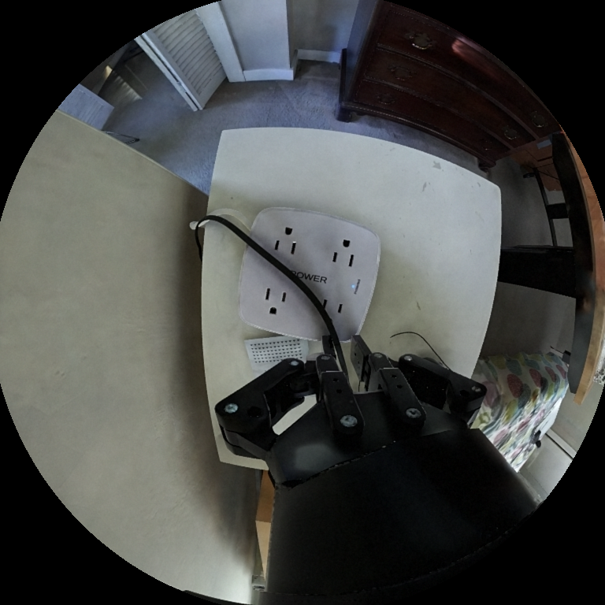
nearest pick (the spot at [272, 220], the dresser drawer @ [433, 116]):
spot at [272, 220]
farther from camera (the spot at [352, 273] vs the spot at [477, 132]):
spot at [477, 132]
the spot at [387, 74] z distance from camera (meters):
0.387
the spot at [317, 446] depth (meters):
0.062
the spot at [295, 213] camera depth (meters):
0.152
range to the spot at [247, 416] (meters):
0.074
